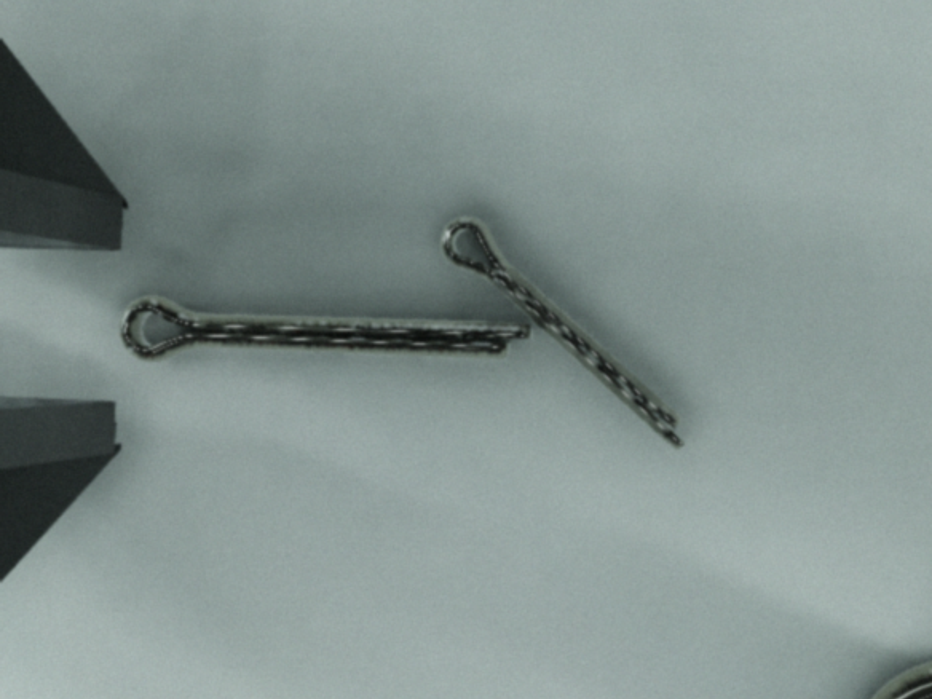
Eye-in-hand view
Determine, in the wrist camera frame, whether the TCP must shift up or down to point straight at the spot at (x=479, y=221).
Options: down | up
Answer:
up
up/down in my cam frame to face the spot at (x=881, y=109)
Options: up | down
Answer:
up
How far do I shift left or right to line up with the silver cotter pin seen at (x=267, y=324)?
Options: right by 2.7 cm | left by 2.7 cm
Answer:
right by 2.7 cm
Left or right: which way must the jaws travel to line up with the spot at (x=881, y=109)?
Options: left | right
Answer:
right
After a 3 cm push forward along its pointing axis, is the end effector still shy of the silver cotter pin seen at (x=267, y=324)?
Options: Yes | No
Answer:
No
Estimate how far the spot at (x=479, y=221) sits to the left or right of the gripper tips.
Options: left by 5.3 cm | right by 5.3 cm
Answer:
right by 5.3 cm
